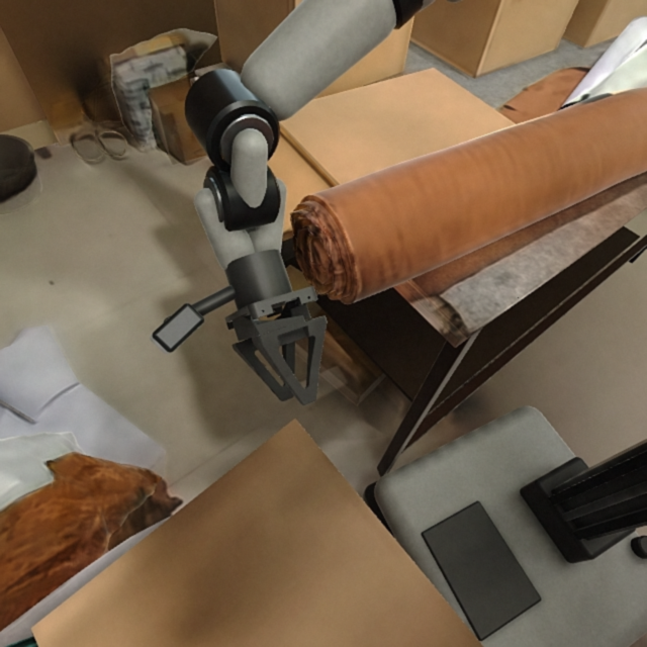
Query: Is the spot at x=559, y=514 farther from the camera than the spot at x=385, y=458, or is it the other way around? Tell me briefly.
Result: The spot at x=385, y=458 lies farther out.
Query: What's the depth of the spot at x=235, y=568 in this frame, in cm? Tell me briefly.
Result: The spot at x=235, y=568 sits about 35.5 cm away.
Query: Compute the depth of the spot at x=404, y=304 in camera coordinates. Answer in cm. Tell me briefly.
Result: Maybe 124.2 cm.
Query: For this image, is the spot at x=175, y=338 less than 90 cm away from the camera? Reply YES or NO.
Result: YES
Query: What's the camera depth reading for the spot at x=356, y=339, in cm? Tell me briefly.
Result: That's 116.5 cm.
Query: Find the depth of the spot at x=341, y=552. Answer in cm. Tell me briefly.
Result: Estimated at 36.7 cm.
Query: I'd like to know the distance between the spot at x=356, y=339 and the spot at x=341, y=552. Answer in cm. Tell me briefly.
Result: roughly 81.6 cm
